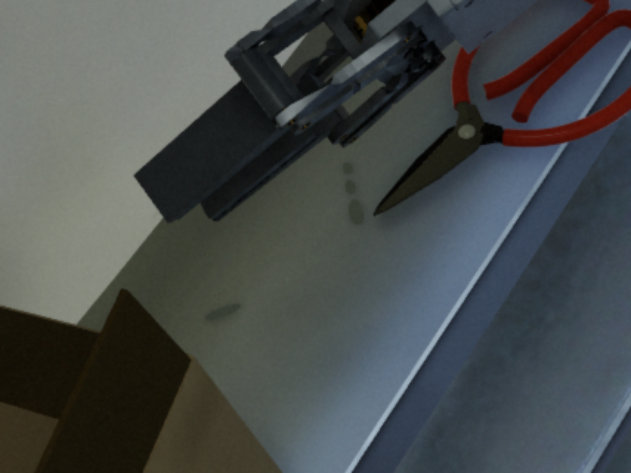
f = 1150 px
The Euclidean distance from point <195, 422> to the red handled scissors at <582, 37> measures 0.29 metres.
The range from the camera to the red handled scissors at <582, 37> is 0.56 metres.
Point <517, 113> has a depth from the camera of 0.55 metres.
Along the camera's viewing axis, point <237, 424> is 0.41 metres out.
